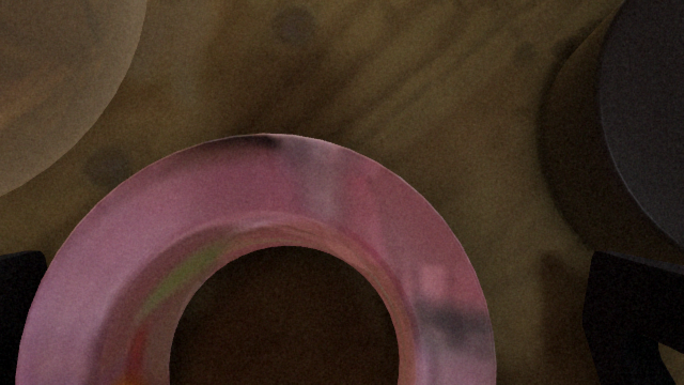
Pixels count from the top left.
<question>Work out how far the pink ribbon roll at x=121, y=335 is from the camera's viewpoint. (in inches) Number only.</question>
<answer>4.0</answer>
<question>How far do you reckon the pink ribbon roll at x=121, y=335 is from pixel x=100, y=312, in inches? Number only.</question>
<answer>0.3</answer>
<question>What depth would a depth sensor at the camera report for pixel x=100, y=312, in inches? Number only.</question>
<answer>3.7</answer>
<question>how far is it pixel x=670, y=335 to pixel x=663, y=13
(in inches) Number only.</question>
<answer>2.3</answer>
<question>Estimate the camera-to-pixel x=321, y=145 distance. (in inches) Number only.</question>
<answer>3.9</answer>
